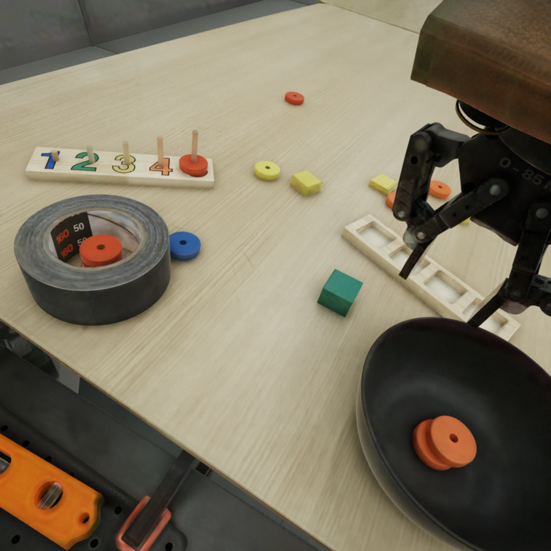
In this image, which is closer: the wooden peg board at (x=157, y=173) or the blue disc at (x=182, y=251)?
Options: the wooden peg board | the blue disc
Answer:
the blue disc
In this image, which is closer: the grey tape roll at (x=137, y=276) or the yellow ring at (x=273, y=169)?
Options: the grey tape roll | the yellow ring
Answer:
the grey tape roll
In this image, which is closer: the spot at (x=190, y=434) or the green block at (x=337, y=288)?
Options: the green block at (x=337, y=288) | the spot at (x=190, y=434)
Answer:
the spot at (x=190, y=434)
